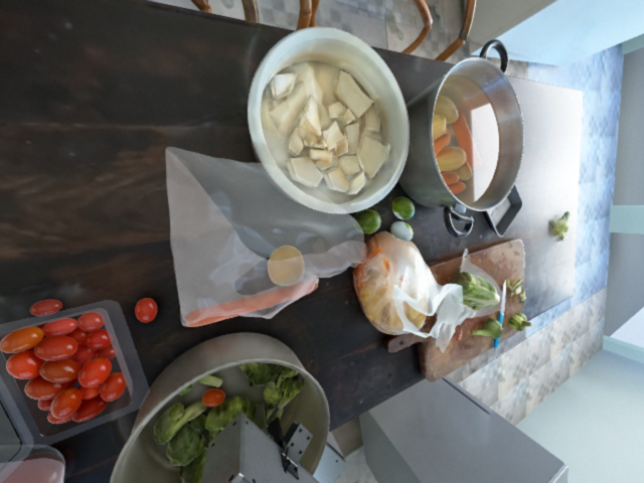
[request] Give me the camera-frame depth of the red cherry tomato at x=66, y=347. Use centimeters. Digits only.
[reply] 30.0
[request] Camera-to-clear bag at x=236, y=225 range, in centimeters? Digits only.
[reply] 36.4
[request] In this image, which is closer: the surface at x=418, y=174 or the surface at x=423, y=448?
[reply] surface at x=418, y=174
